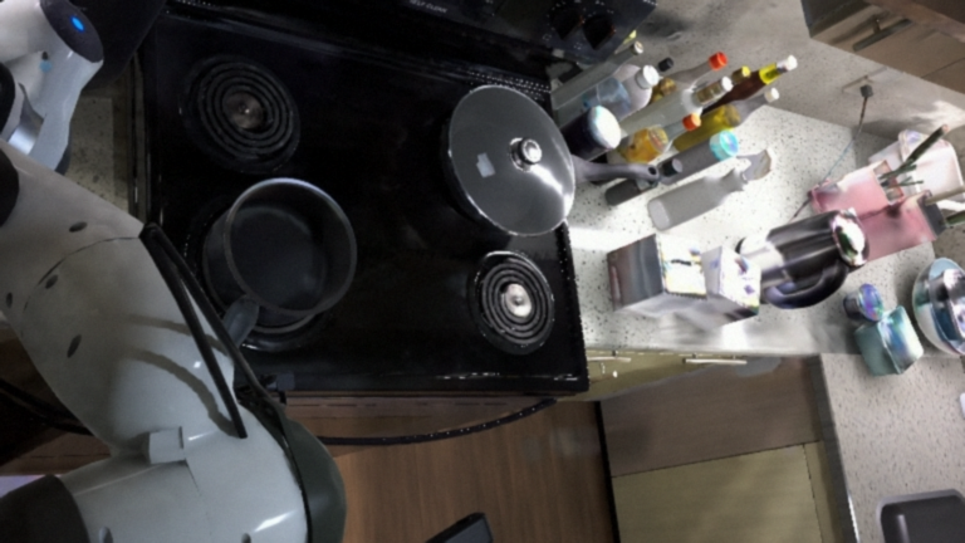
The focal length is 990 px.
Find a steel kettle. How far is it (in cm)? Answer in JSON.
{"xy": [798, 252], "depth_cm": 200.8}
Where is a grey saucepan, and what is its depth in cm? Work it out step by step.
Pixel: (294, 238)
Opposite edges: (212, 280), (349, 222)
Apparent size = √((349 - 212)² + (280 - 222)²) = 149 px
True size ≈ 20.2 cm
Depth = focal length · true size / apparent size = 990 · 20.2 / 149 = 134.2 cm
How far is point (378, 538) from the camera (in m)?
2.393
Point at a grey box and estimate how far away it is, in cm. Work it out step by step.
Pixel: (670, 262)
Opposite edges: (609, 281), (702, 268)
Apparent size = √((702 - 609)² + (281 - 268)²) = 94 px
True size ≈ 17.3 cm
Depth = focal length · true size / apparent size = 990 · 17.3 / 94 = 182.2 cm
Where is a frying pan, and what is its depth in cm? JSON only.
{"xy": [592, 169], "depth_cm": 173.9}
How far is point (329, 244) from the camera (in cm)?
141.0
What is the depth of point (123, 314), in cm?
56.5
